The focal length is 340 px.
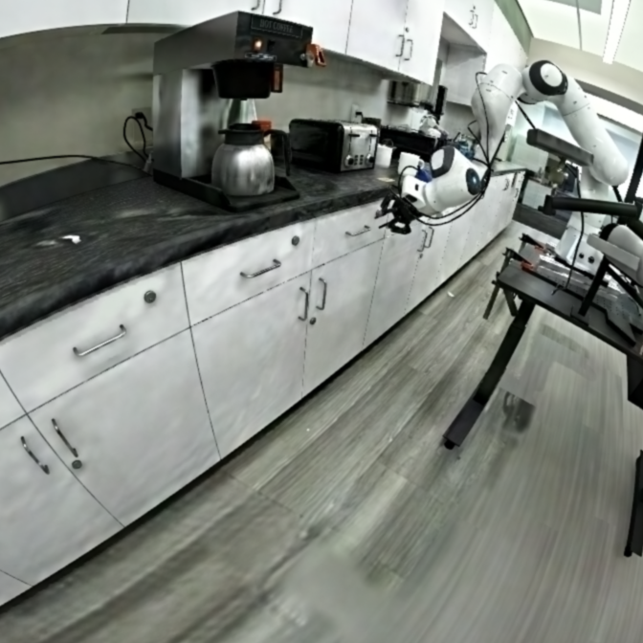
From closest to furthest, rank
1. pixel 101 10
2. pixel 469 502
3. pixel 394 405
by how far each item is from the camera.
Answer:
pixel 101 10 < pixel 469 502 < pixel 394 405

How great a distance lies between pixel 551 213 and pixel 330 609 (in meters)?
1.155

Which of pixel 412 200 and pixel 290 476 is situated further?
pixel 290 476

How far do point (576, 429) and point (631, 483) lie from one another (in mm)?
443

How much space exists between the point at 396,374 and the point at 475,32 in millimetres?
2317

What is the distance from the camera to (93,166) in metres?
0.816

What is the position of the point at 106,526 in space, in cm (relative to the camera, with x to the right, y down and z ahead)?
(-61.6, 58.6, 71.3)

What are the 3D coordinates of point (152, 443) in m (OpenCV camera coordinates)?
(-0.429, 0.310, 0.754)

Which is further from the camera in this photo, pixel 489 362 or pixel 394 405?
pixel 489 362

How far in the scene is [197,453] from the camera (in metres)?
0.919

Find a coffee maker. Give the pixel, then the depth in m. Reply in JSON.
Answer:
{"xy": [229, 57], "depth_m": 0.512}

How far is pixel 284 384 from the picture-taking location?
1.139 metres

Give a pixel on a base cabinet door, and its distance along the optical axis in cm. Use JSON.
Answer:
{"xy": [119, 435], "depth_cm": 65.6}

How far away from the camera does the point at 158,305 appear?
2.021 ft

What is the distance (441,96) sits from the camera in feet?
6.739

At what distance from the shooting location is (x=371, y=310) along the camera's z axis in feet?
4.692

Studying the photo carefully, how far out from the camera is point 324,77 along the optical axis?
52.90 inches

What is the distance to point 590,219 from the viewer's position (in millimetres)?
772

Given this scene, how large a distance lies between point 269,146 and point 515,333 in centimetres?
113.2
